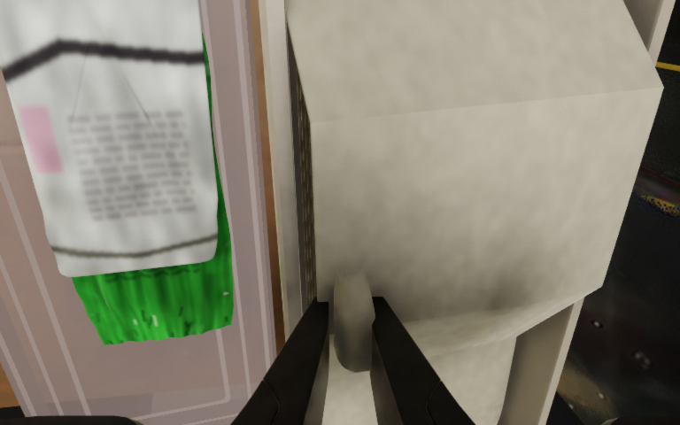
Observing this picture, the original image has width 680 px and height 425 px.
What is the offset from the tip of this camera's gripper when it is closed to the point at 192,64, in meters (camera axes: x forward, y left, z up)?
(0.026, 0.051, 0.078)

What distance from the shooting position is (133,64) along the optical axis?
0.149 meters

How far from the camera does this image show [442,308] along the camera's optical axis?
13.6cm

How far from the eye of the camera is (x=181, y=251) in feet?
0.606

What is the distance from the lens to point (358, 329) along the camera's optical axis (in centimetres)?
11.3

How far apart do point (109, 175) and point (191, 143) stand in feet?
0.100

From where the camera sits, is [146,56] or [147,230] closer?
[146,56]

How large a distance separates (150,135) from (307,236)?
0.084 m

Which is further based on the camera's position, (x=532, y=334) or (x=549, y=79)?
(x=532, y=334)

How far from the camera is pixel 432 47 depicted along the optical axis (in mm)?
109

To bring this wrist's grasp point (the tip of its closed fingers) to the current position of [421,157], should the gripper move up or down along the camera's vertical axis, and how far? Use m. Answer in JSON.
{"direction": "up", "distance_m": 0.041}

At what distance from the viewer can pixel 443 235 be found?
122 millimetres

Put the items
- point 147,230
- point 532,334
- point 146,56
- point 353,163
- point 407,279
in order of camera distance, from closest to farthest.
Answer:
point 353,163 → point 407,279 → point 146,56 → point 147,230 → point 532,334

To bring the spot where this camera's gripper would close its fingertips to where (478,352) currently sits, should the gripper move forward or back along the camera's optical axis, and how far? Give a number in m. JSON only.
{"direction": "forward", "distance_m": 0.071}

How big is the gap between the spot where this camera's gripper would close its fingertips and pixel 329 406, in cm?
8.4

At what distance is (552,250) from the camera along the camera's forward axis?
0.440 ft

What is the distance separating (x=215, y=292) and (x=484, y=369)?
12.6cm

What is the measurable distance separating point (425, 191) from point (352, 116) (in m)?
0.028

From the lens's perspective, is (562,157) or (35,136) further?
(35,136)

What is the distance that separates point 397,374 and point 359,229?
0.035 metres

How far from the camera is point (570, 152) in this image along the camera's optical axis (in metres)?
0.119

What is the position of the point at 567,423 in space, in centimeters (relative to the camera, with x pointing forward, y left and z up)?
(50.3, -24.7, -23.0)

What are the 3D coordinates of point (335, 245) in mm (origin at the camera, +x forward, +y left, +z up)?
(114, 1, -8)

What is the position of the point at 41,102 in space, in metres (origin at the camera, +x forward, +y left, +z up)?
(0.148, 0.095, 0.035)

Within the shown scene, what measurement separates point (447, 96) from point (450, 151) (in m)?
0.013

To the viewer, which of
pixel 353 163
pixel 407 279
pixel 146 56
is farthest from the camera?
pixel 146 56

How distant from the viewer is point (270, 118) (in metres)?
0.114
